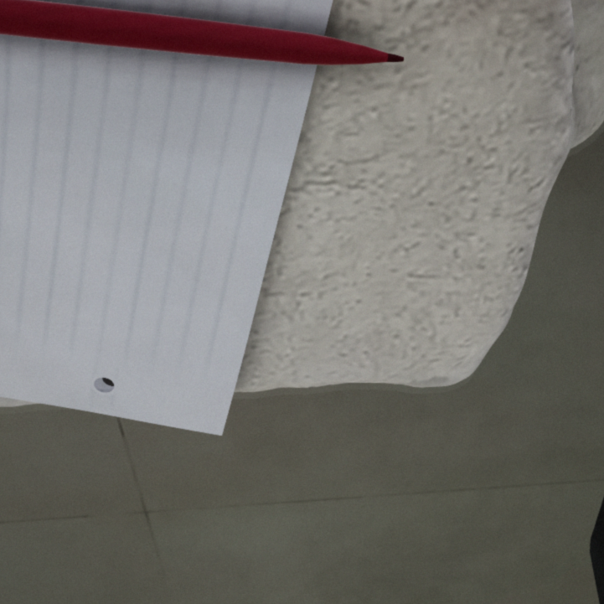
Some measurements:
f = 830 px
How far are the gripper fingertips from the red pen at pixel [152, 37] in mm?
122 mm
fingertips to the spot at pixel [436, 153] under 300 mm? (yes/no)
yes
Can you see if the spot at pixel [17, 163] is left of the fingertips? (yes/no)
yes
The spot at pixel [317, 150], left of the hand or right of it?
right
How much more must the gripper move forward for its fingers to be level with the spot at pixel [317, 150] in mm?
128 mm
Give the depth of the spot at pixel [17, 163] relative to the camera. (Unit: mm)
211 mm
